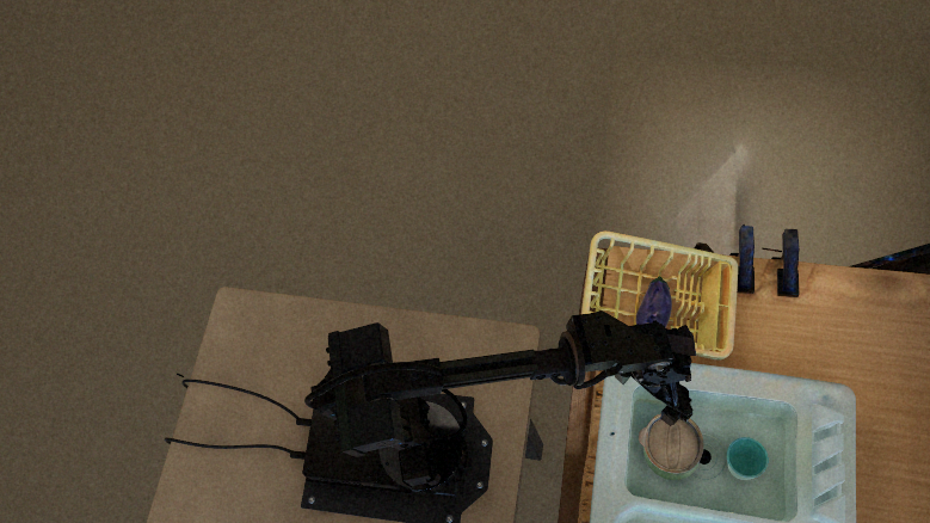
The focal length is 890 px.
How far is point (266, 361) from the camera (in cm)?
121.8
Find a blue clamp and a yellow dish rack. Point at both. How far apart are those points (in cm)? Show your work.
Blue clamp: at (790, 269), depth ≈ 108.0 cm
Yellow dish rack: at (712, 338), depth ≈ 105.0 cm
Offset in the image plane ≈ 13.1 cm
Depth offset = 108.0 - 105.0 = 3.0 cm
Total distance = sqrt(offset in the image plane^2 + depth offset^2) = sqrt(13.1^2 + 3.0^2) = 13.4 cm
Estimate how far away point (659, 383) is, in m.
0.841
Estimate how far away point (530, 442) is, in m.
1.622
